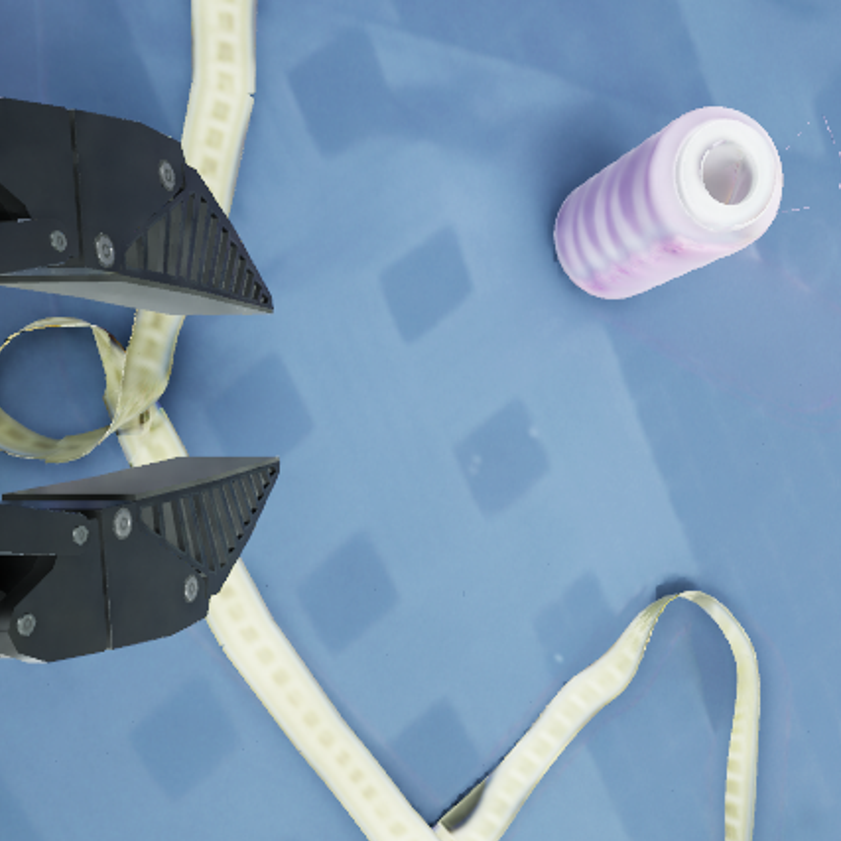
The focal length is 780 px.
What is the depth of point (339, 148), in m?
0.287
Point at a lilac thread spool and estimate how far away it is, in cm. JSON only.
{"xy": [710, 209], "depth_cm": 21.1}
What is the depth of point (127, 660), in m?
0.288
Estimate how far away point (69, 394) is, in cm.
27.4
